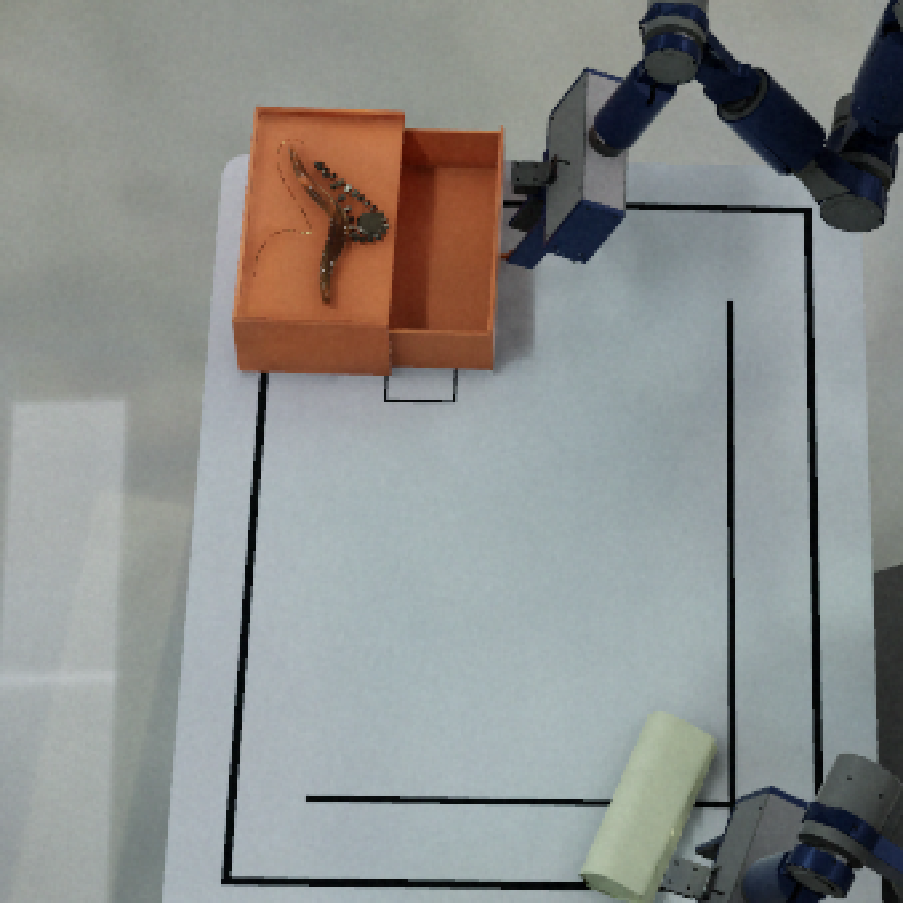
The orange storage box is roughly 0.25 metres across.
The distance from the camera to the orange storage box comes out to 3.52 metres.
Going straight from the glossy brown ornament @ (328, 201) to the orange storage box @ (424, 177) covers 0.15 metres.
